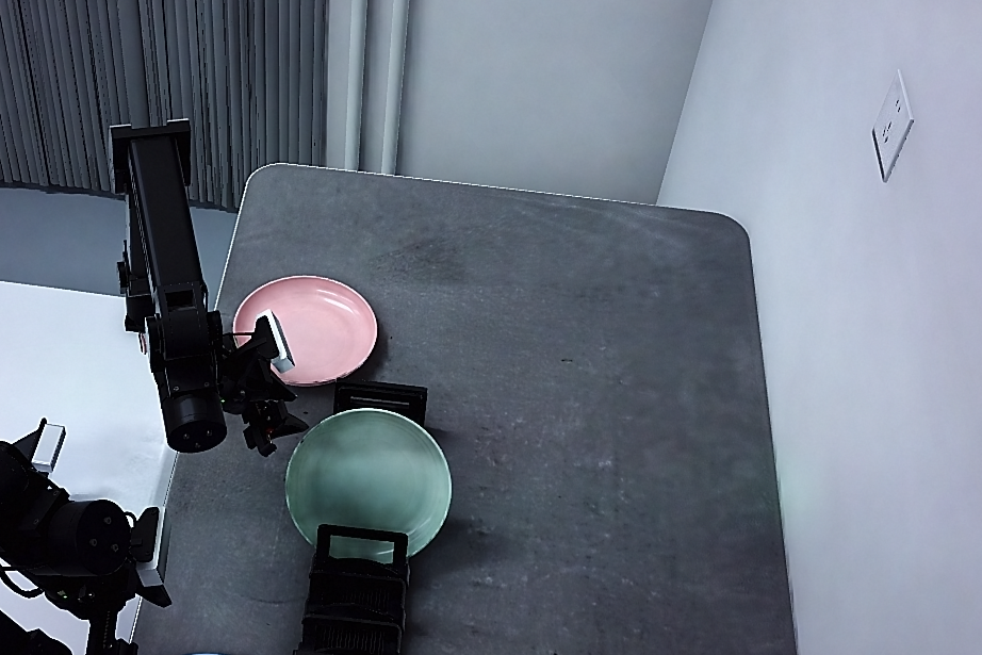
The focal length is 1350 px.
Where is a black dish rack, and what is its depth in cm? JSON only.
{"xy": [346, 594], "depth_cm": 160.0}
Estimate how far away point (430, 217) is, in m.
2.045
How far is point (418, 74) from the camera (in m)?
2.787
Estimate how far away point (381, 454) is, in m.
1.612
